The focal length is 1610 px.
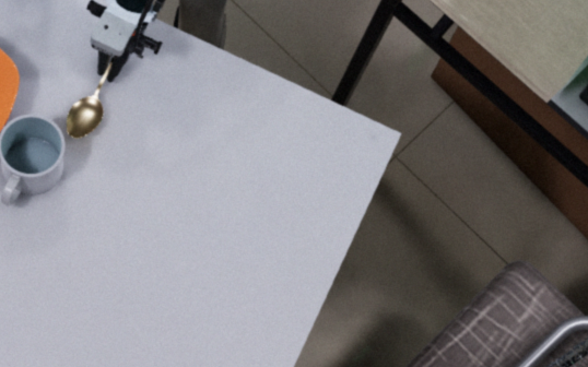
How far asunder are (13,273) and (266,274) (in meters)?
0.332

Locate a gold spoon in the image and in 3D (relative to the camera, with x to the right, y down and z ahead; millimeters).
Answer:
[78,120], at (-291, -84, 2159)

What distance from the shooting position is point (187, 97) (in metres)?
2.208

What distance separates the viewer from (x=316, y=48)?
10.110 ft

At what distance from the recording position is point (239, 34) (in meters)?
3.070

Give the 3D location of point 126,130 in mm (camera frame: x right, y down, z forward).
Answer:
(-228, -72, 2181)

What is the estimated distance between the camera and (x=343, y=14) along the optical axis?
10.210 ft

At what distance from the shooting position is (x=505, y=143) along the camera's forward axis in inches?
119.27

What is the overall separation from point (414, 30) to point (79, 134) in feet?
2.129

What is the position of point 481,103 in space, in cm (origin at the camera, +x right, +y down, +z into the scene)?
(34.6, -14.9, 299.5)

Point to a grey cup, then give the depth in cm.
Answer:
(32, 156), 214.8 cm

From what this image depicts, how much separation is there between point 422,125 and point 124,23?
42.87 inches

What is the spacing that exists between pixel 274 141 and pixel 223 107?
0.278ft

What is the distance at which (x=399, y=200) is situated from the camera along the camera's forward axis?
300.4cm

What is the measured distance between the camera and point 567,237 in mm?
3024

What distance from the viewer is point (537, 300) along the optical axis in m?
2.504
